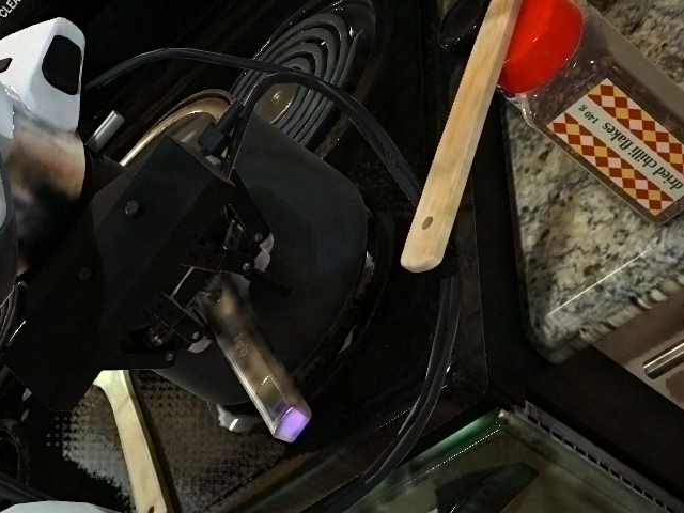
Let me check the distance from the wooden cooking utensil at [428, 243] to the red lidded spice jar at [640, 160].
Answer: 15.1 cm
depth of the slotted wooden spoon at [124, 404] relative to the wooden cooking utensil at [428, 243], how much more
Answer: 38.0 cm
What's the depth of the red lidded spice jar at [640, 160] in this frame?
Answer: 76.6 cm
